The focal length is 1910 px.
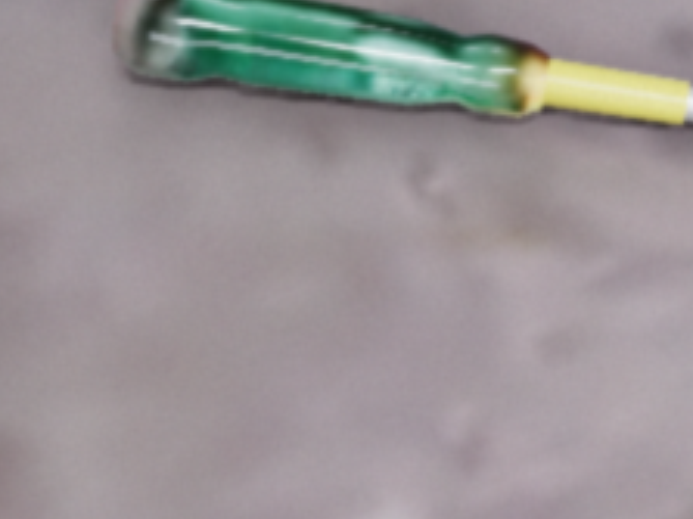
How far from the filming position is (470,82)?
36.9 cm

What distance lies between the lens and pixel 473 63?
369 mm

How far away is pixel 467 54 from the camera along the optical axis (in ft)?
1.213

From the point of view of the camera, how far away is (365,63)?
14.53 inches

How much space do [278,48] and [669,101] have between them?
76mm

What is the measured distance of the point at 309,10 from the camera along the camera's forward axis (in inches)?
14.62

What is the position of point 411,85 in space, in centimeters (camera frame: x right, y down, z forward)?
(1.3, -3.4, 37.0)

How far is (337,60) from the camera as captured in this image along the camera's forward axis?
1.212ft

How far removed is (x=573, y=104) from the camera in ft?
1.221

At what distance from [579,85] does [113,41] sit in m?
0.091

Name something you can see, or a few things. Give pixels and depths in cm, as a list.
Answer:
- green yellow screwdriver (358, 60): 36.9 cm

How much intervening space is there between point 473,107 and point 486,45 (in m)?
0.012

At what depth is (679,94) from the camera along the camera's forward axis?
369 mm

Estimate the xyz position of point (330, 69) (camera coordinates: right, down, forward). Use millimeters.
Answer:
(-3, -37, 370)
